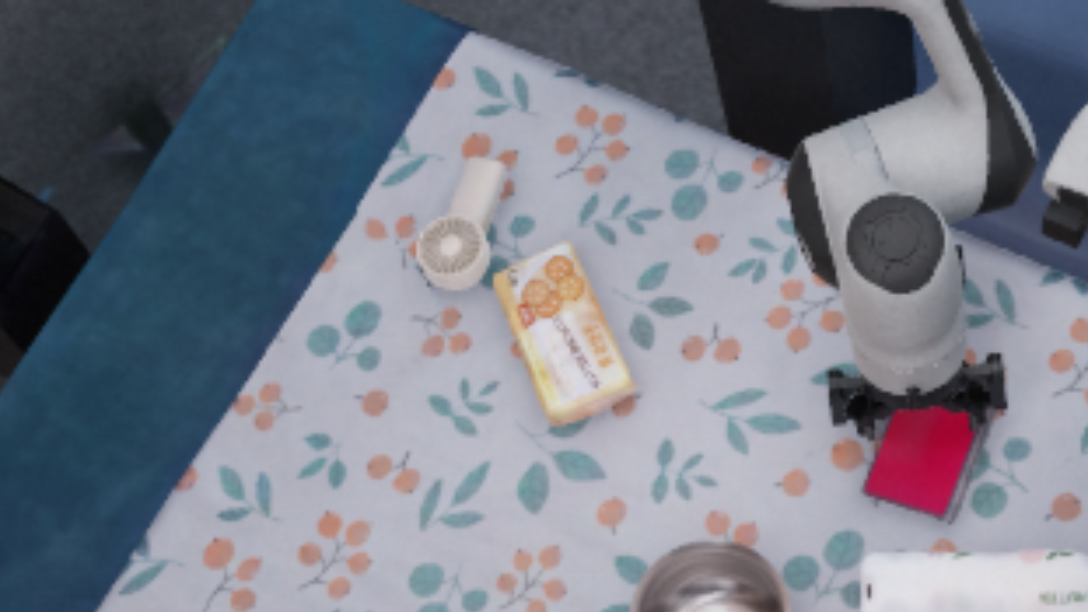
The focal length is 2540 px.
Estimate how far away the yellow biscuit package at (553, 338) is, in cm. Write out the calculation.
Real span ~ 7.8 cm
Edge pixels: (521, 353), (604, 316)
Apparent span = sqrt((604 - 521)**2 + (353 - 316)**2) = 91 px
Depth = focal length * real span / apparent span = 2540 * 7.8 / 91 = 217.7 cm
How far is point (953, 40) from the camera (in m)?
1.77
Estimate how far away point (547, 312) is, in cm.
218.1
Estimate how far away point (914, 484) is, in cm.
208.0
